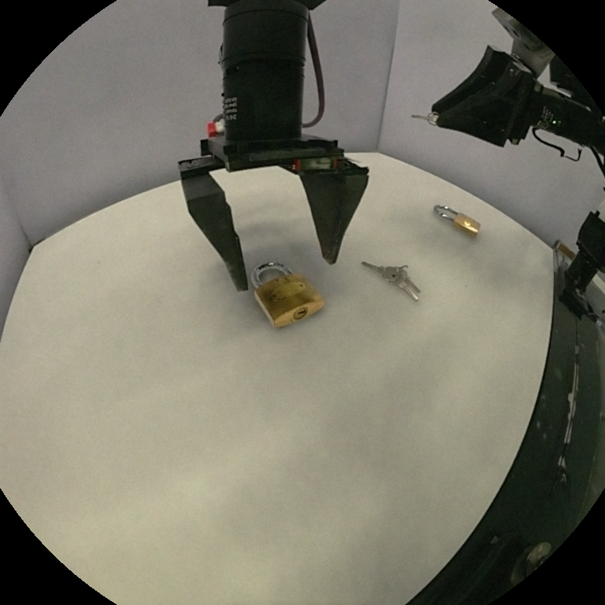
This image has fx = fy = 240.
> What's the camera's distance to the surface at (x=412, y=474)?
0.122m
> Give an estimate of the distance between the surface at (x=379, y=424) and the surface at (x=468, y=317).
0.161m
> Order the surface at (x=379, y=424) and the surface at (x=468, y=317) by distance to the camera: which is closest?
The surface at (x=379, y=424)
